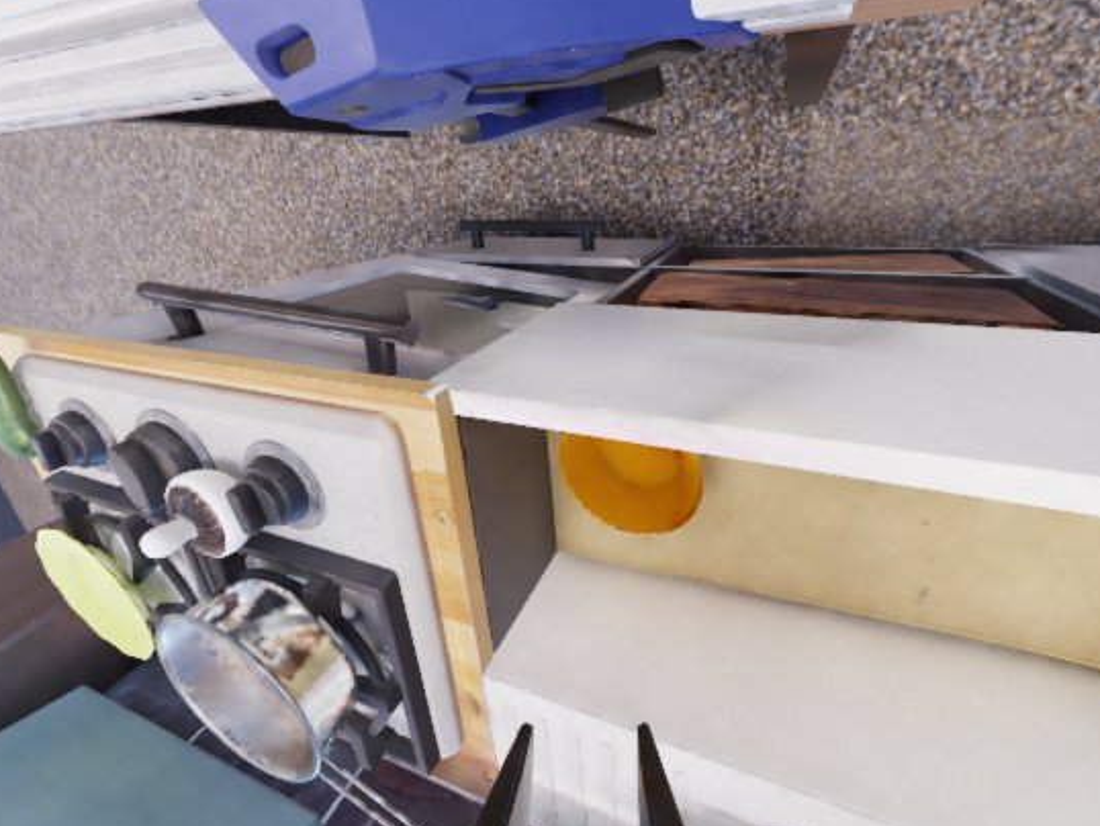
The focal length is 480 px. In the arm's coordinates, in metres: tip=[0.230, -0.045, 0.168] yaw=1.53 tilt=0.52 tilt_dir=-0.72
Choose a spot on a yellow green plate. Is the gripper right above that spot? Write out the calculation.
Yellow green plate: pixel (107, 595)
Spot straight below the gripper: (689, 452)
Offset right in the picture ≈ -0.335 m
Offset up in the picture ≈ -0.113 m
Picture right, in the arm's axes = (cos(yaw), sin(yaw)) = (cos(1.53), sin(1.53)) = (0.041, 0.999)
Picture up, in the arm's axes = (-sin(yaw), cos(yaw)) = (-0.999, 0.041)
Move = offset right * picture right + offset up * picture up = -0.335 * (0.041, 0.999) + (-0.113) * (-0.999, 0.041) = (0.099, -0.339) m
Target = tip + move = (0.230, -0.045) + (0.099, -0.339) = (0.329, -0.384) m
Length of the move = sqrt(0.099^2 + (-0.339)^2) = 0.353 m
Lined up (within 0.02 m)? 0.353 >= 0.02, so no
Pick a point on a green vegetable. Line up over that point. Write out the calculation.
Green vegetable: pixel (9, 424)
Spot straight below the gripper: (689, 452)
Offset right in the picture ≈ -0.387 m
Offset up in the picture ≈ -0.008 m, ignoring height (the point only appears above the landing spot because of the viewpoint)
Picture right, in the arm's axes = (cos(yaw), sin(yaw)) = (cos(1.53), sin(1.53)) = (0.041, 0.999)
Picture up, in the arm's axes = (-sin(yaw), cos(yaw)) = (-0.999, 0.041)
Move = offset right * picture right + offset up * picture up = -0.387 * (0.041, 0.999) + (-0.008) * (-0.999, 0.041) = (-0.008, -0.387) m
Target = tip + move = (0.230, -0.045) + (-0.008, -0.387) = (0.222, -0.432) m
Length of the move = sqrt((-0.008)^2 + (-0.387)^2) = 0.387 m
Lined up before moving (within 0.02 m)? 0.387 >= 0.02, so no
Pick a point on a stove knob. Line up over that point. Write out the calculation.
Stove knob: pixel (156, 444)
Spot straight below the gripper: (689, 452)
Offset right in the picture ≈ -0.245 m
Offset up in the picture ≈ 0.009 m
Picture right, in the arm's axes = (cos(yaw), sin(yaw)) = (cos(1.53), sin(1.53)) = (0.041, 0.999)
Picture up, in the arm's axes = (-sin(yaw), cos(yaw)) = (-0.999, 0.041)
Move = offset right * picture right + offset up * picture up = -0.245 * (0.041, 0.999) + 0.009 * (-0.999, 0.041) = (-0.019, -0.244) m
Target = tip + move = (0.230, -0.045) + (-0.019, -0.244) = (0.211, -0.289) m
Length of the move = sqrt((-0.019)^2 + (-0.244)^2) = 0.245 m
Lined up before moving (within 0.02 m)? 0.245 >= 0.02, so no
